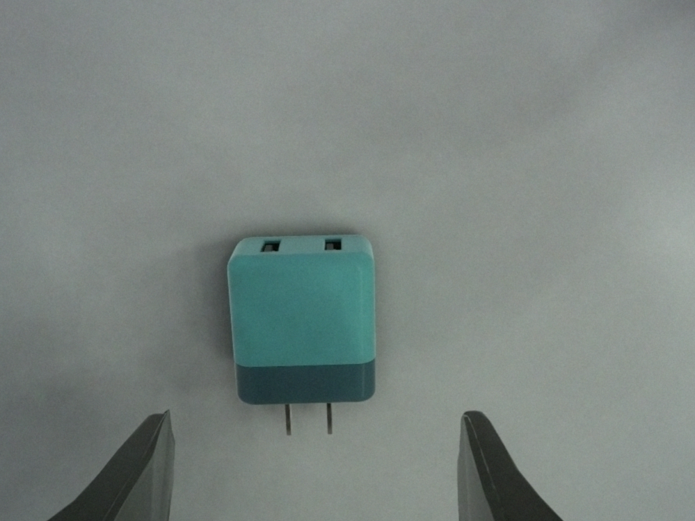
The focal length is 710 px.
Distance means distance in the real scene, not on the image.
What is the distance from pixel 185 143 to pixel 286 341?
66 millimetres

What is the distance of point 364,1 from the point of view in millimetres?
200

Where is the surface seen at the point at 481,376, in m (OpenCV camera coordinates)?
(0.044, 0.038, 0.234)

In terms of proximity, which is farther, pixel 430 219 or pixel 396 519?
pixel 396 519

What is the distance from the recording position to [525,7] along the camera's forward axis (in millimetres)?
201

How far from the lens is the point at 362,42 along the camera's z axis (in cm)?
20.3

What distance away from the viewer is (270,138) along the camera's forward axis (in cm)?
21.1

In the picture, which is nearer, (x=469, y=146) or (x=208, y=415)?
(x=469, y=146)

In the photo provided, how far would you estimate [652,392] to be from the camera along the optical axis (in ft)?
0.78

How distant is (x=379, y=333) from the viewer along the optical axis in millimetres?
229

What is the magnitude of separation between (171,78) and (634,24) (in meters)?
0.13

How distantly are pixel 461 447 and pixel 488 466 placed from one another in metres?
0.02

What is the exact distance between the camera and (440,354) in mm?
232

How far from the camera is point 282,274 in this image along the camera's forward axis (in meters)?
0.20

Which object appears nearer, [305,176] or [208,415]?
[305,176]

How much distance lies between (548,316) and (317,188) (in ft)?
0.28

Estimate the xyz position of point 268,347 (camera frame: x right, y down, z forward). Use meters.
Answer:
(-0.022, 0.025, 0.201)
